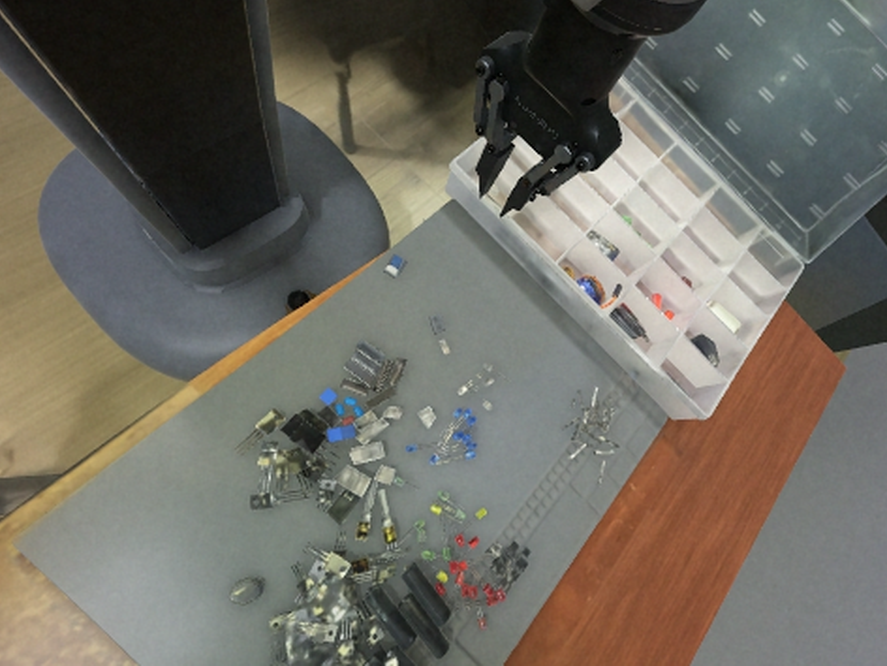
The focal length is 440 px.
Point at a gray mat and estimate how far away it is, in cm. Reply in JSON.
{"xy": [160, 599], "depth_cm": 29.1}
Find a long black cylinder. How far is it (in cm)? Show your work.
Pixel: (414, 610)
Endpoints: (403, 598), (445, 654)
Apparent size = √((445 − 403)² + (654 − 598)²) = 70 px
Real size ≈ 4.8 cm
Depth = focal length × real size / apparent size = 440 × 4.8 / 70 = 30.2 cm
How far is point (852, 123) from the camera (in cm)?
47.0
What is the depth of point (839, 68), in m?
0.466
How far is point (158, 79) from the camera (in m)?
0.384
